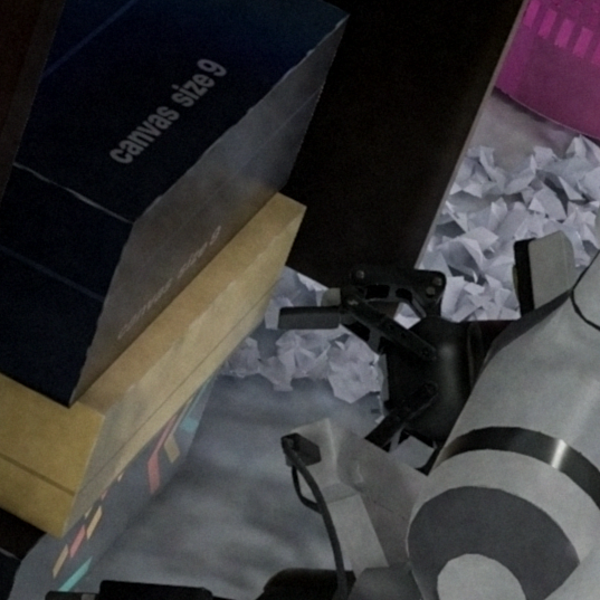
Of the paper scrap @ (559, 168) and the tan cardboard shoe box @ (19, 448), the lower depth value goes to the tan cardboard shoe box.
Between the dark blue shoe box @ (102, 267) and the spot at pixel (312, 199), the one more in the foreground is the dark blue shoe box @ (102, 267).
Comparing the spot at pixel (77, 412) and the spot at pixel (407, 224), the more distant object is the spot at pixel (407, 224).
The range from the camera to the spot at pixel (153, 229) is 1.69 metres.
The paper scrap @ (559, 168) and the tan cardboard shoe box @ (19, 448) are 0.84 metres apart.
